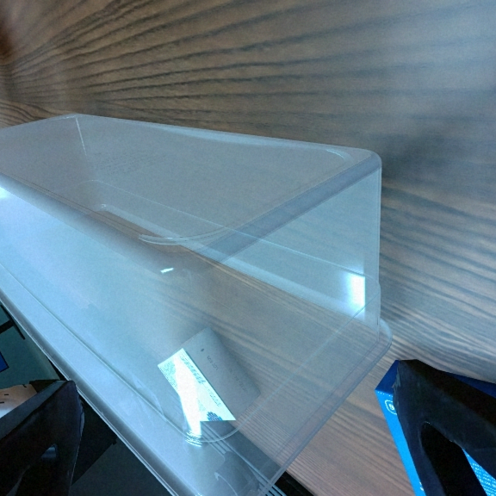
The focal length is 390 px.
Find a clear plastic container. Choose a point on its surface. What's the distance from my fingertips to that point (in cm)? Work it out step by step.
Where the fingertips would meet: pixel (236, 393), depth: about 10.1 cm
Clear plastic container: pixel (211, 283), depth: about 10.5 cm
Ahead = object depth - fingertip depth = 10.5 - 10.1 = 0.4 cm
Right of the fingertips: about -0.7 cm
Down from the fingertips: about -2.8 cm
Straight-line distance = sqrt(ahead^2 + right^2 + down^2) = sqrt(0.4^2 + (-0.7)^2 + (-2.8)^2) = 2.9 cm
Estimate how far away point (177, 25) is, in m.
0.211
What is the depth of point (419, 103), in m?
0.144
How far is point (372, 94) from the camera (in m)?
0.155
